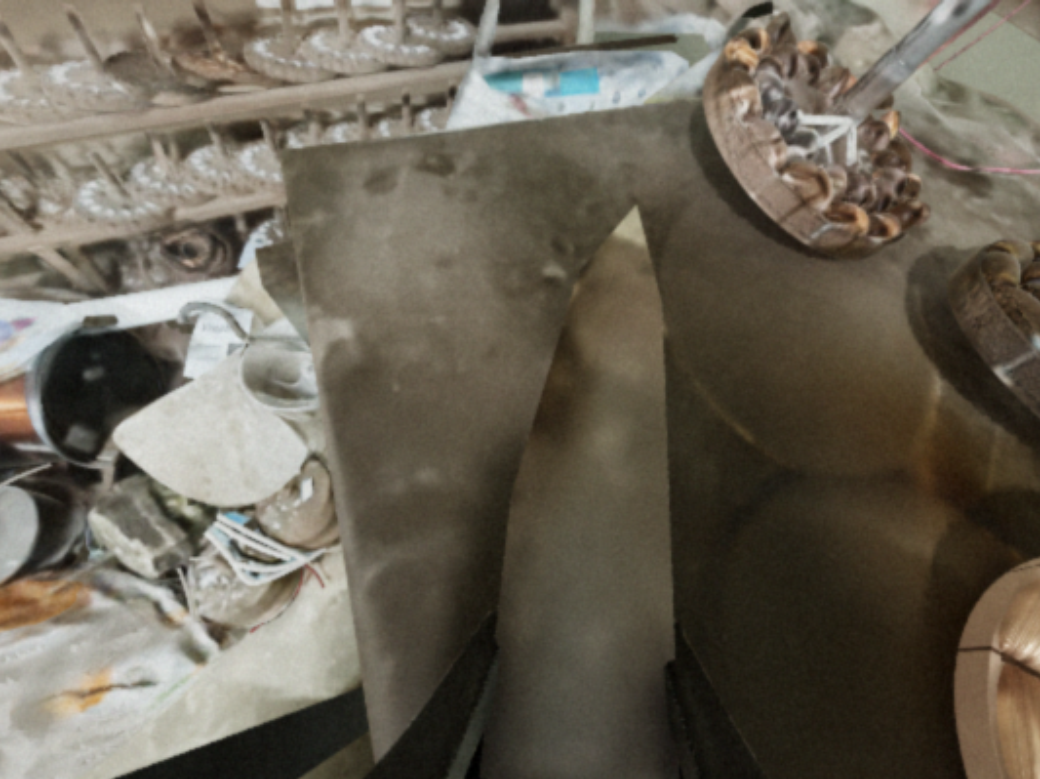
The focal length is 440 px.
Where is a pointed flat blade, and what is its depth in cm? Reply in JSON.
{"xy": [590, 473], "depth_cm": 9.7}
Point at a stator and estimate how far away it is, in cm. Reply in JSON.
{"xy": [760, 81], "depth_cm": 21.6}
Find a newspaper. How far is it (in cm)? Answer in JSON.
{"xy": [4, 334], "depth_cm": 60.1}
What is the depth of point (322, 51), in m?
0.692
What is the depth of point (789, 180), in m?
0.201
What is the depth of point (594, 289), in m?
0.130
